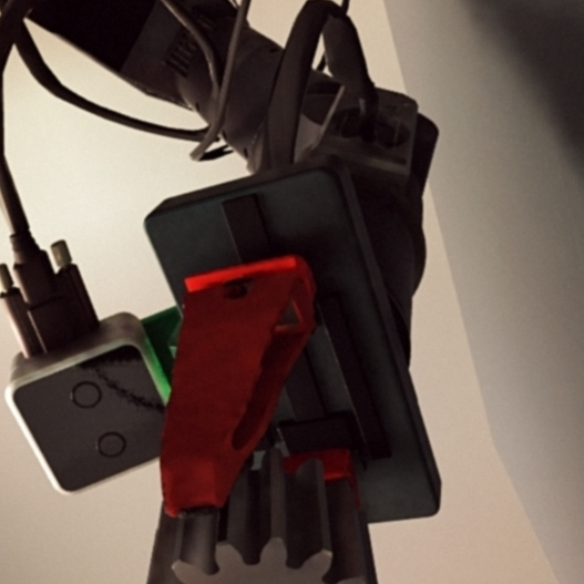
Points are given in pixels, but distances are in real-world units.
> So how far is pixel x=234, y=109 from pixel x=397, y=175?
184 mm
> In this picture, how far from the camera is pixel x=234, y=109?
424 mm
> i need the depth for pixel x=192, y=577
126 mm
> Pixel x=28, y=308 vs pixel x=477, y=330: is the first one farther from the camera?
no
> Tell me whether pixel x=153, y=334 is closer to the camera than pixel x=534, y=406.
yes
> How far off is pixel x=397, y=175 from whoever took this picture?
263 mm
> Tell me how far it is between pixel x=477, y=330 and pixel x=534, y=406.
305 mm
